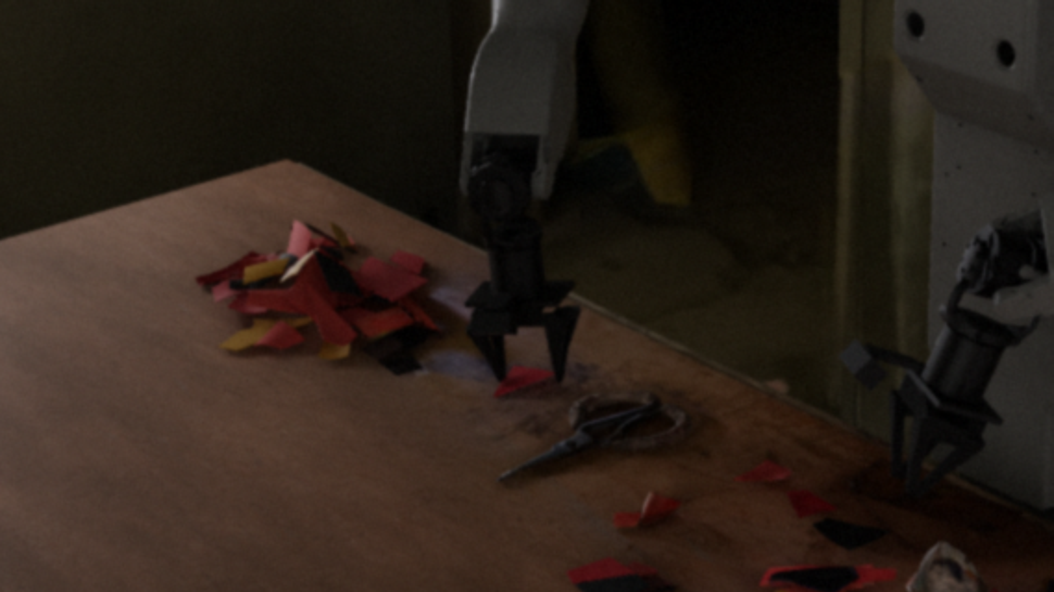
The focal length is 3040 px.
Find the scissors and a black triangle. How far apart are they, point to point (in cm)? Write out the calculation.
Scissors: at (582, 439), depth ~ 308.0 cm
Black triangle: at (836, 576), depth ~ 277.6 cm
Offset across the image ~ 25.3 cm
Depth offset = 308.0 - 277.6 = 30.4 cm
Distance = sqrt(offset across the image**2 + depth offset**2) = sqrt(25.3**2 + 30.4**2) = 39.6 cm
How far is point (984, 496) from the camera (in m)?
2.989
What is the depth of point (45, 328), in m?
3.401
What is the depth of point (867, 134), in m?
4.588
